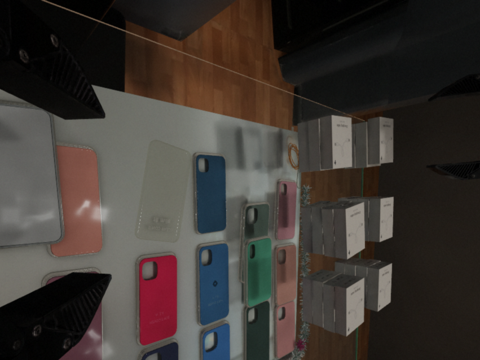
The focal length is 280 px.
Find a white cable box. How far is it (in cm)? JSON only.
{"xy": [337, 141], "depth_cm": 43.4}
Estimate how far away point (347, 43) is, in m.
1.633
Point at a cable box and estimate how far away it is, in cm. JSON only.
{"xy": [317, 283], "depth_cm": 47.4}
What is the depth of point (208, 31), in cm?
155.9
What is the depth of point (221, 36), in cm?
162.3
